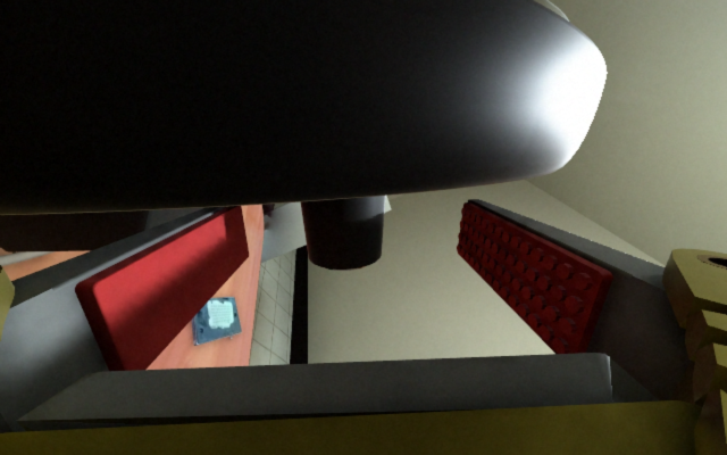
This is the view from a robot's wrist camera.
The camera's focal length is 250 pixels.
How far away does point (381, 204) sit from the point where this was shot?
(A) 9cm (B) 5cm (C) 15cm (D) 3cm
Answer: A
So how far away from us is point (506, 224) in this picture?
(A) 7cm (B) 4cm (C) 2cm
Answer: A
Estimate the distance that separates point (381, 204) and the blue-grey rectangular block at (215, 312).
(A) 3cm (B) 35cm (C) 7cm (D) 16cm
Answer: B
Need depth of the blue-grey rectangular block at (215, 312) from the camera.
(A) 19cm (B) 34cm
Answer: B
